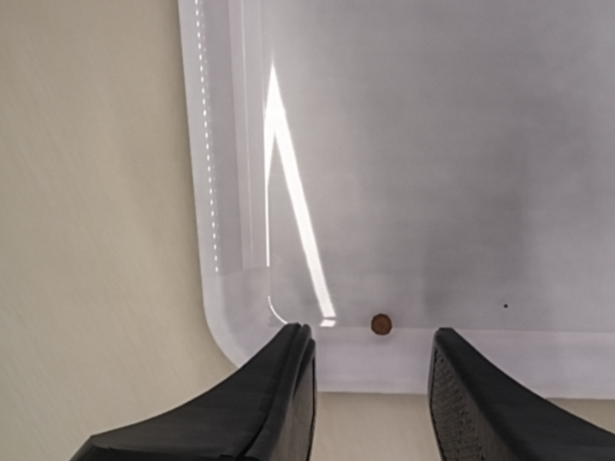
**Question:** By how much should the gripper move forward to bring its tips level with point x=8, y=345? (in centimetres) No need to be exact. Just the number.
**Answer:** 3

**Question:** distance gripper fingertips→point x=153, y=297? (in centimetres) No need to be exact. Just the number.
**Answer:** 8

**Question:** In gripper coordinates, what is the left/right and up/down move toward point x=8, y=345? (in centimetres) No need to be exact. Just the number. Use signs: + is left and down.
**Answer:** (14, 2)

